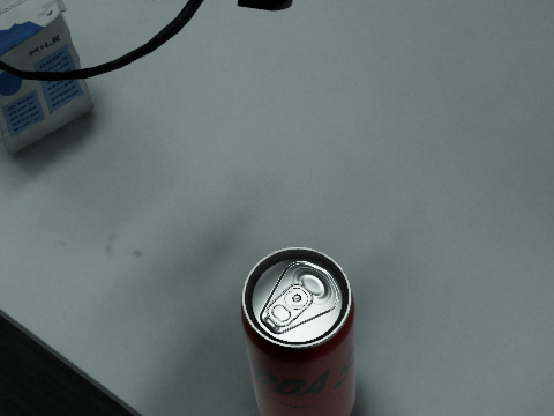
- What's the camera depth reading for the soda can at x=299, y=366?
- about 72.2 centimeters
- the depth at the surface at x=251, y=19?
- about 96.7 centimeters
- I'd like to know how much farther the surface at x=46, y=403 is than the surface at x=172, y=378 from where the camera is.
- about 78.6 centimeters
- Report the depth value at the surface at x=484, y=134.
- about 91.9 centimeters
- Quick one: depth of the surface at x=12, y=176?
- about 92.2 centimeters
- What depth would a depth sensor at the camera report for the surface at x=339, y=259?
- about 88.5 centimeters
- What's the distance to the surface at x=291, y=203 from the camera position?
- about 90.4 centimeters
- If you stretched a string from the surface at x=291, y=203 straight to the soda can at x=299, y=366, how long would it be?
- about 19.9 centimeters
